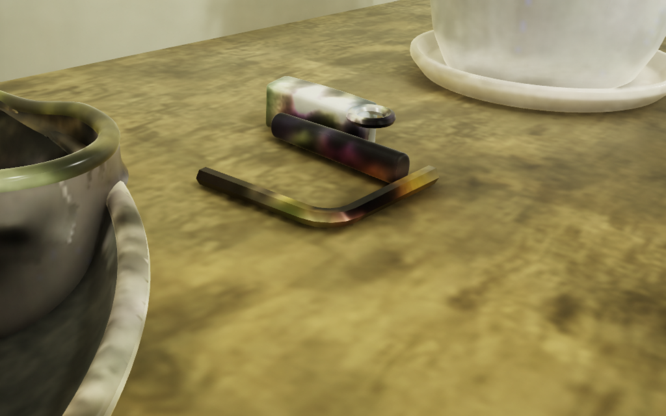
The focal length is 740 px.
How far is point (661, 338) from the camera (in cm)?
20.8
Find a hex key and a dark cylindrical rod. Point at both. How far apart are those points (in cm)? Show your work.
Hex key: at (345, 215), depth ≈ 25.5 cm
Dark cylindrical rod: at (345, 145), depth ≈ 30.2 cm
Offset across the image ≈ 2.8 cm
Depth offset = 30.2 - 25.5 = 4.7 cm
Distance = sqrt(offset across the image^2 + depth offset^2) = sqrt(2.8^2 + 4.7^2) = 5.5 cm
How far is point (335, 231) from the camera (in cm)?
25.5
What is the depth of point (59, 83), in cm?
39.3
